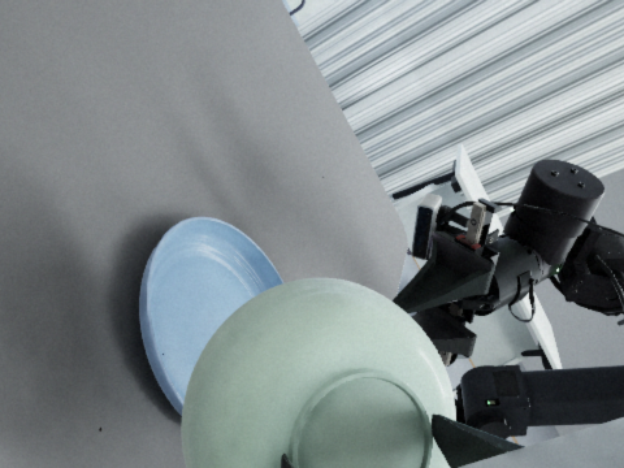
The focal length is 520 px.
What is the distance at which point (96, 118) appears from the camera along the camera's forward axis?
427mm

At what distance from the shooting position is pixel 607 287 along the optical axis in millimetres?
465

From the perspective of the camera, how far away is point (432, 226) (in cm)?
48.2

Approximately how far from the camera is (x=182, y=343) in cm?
40.2

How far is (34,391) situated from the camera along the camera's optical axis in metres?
0.295

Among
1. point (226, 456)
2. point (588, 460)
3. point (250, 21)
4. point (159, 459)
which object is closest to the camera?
point (588, 460)

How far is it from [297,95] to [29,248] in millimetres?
601

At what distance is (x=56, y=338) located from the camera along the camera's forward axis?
0.320 metres

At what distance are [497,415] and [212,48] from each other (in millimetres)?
565

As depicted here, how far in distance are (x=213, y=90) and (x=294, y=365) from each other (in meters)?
0.481

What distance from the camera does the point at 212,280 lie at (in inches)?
18.29

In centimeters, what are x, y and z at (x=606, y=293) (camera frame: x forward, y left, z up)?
(46.9, -26.9, -5.4)

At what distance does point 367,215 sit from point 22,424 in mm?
706

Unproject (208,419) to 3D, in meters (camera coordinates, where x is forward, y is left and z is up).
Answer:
(0.213, 0.043, -0.076)

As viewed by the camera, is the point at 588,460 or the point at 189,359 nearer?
the point at 588,460

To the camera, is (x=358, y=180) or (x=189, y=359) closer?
(x=189, y=359)

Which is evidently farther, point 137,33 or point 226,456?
point 137,33

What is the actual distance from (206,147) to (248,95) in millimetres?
174

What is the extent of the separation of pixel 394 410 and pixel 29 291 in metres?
0.234

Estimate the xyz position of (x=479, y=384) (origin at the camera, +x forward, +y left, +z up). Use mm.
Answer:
(621, -202, -181)

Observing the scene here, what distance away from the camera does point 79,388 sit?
32.0cm

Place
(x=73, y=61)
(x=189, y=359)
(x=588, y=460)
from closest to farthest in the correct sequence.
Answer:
(x=588, y=460) < (x=189, y=359) < (x=73, y=61)

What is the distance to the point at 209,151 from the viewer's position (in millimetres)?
556
